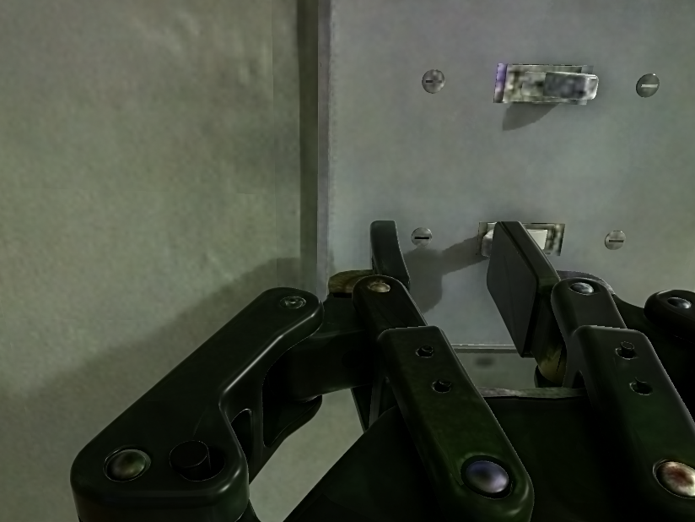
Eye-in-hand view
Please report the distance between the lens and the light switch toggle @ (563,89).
161 mm
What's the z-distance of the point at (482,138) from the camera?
173 mm
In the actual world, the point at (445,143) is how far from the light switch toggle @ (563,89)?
34 mm
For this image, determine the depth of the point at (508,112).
170 mm
